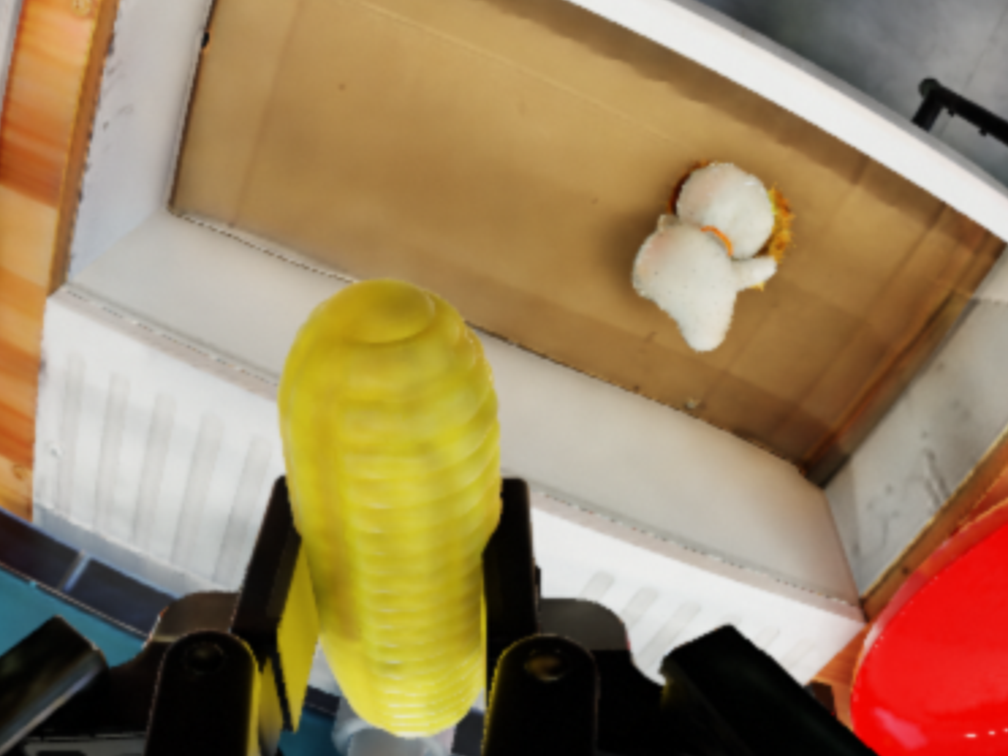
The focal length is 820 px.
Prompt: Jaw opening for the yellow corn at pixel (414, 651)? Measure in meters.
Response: ~0.029m

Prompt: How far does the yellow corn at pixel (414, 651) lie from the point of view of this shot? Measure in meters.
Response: ~0.113m

